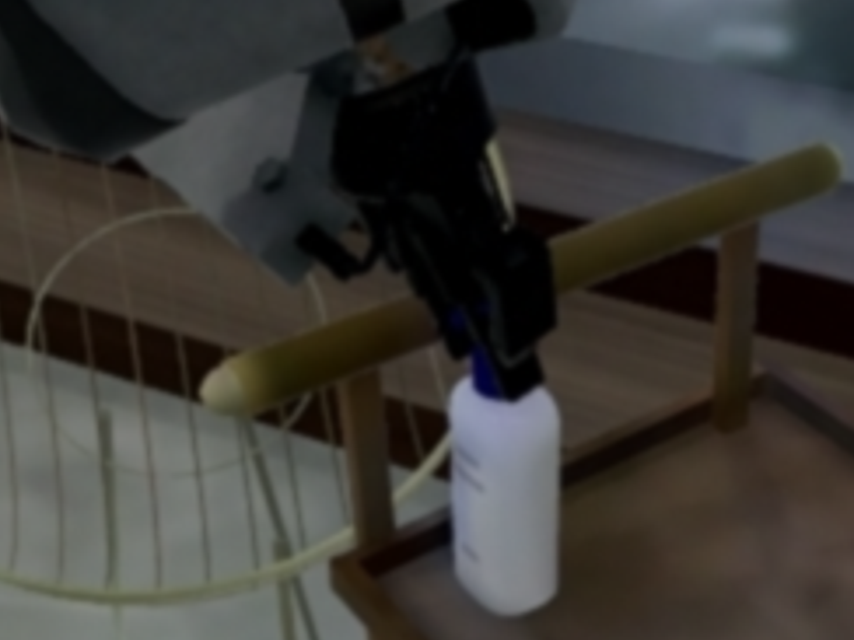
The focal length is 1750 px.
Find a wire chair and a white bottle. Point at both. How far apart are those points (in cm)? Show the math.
Wire chair: at (285, 585), depth ≈ 129.3 cm
White bottle: at (523, 442), depth ≈ 80.5 cm
Gap across the image ≈ 18.4 cm
Depth gap = 129.3 − 80.5 = 48.8 cm
Straight-line distance = √(gap across the image² + depth gap²) = √(18.4² + 48.8²) = 52.2 cm
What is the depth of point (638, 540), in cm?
91.8
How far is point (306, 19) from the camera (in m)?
0.527
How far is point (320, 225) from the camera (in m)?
0.612
